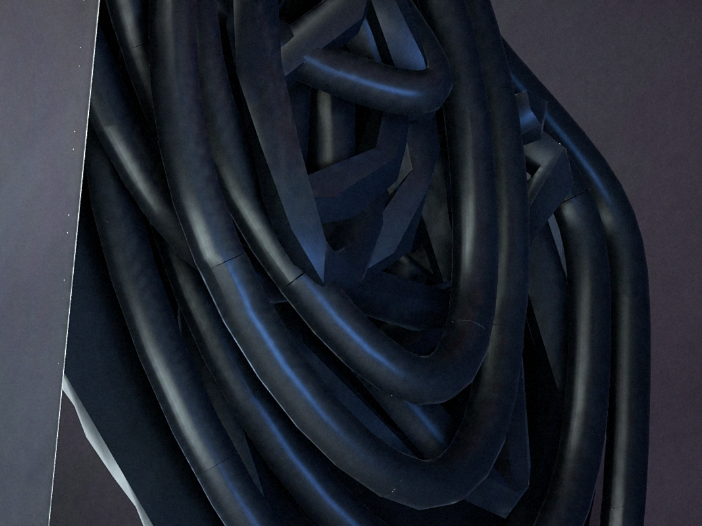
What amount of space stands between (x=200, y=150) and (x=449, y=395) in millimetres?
61

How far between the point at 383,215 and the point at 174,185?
5.0cm

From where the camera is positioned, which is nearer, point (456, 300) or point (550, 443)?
point (456, 300)

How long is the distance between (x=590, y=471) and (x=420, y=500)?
54mm

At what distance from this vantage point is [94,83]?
0.551m

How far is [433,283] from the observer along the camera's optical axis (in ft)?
1.963

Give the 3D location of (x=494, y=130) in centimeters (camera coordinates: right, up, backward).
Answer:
(2.6, 2.4, -58.9)

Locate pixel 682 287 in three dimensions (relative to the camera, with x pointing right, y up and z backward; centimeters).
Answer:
(17.0, -1.3, -168.5)

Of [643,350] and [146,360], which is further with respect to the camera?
[643,350]

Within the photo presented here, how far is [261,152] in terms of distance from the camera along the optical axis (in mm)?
539

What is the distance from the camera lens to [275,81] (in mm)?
547

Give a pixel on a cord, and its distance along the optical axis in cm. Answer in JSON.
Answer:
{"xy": [381, 84], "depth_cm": 56.9}

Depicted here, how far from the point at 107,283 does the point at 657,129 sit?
1.197 metres

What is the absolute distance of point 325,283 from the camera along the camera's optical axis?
21.34 inches

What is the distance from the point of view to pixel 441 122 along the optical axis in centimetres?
60.5

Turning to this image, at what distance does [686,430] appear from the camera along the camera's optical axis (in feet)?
5.409

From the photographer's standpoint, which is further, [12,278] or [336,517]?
[336,517]

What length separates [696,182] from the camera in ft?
5.584
